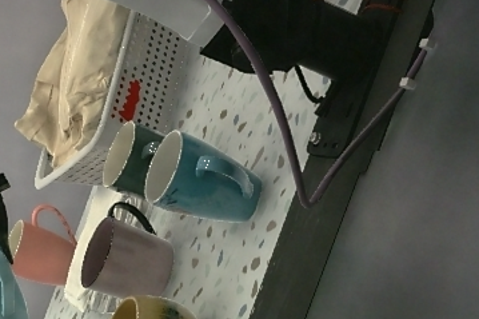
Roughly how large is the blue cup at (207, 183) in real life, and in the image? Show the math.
True size ≈ 12.3 cm
Edge pixels: (151, 161), (257, 203)
Apparent size = √((257 - 151)² + (203 - 161)²) = 114 px
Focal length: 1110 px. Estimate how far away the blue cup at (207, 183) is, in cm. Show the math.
Distance from the camera = focal length × true size / apparent size = 1110 × 12.3 / 114 = 119.8 cm
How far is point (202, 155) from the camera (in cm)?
112.5
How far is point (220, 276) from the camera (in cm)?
118.4
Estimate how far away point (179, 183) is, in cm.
111.5
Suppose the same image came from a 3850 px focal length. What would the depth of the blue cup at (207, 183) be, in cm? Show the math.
Distance from the camera = focal length × true size / apparent size = 3850 × 12.3 / 114 = 415.4 cm
